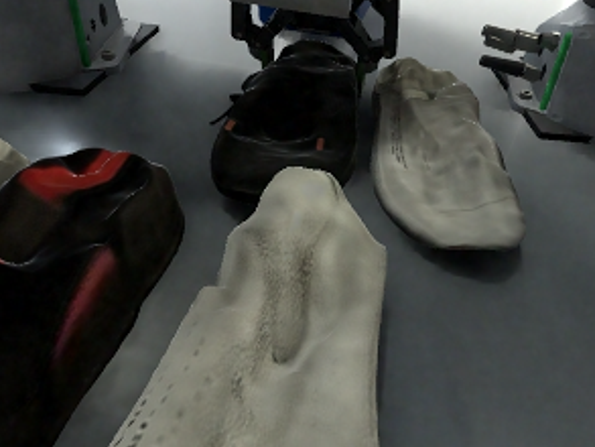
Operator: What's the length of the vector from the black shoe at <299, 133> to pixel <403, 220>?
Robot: Looks like 12.4 cm.
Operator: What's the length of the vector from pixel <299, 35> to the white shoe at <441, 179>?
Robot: Looks like 37.8 cm.
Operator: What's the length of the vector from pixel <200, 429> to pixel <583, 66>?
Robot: Looks like 43.0 cm.
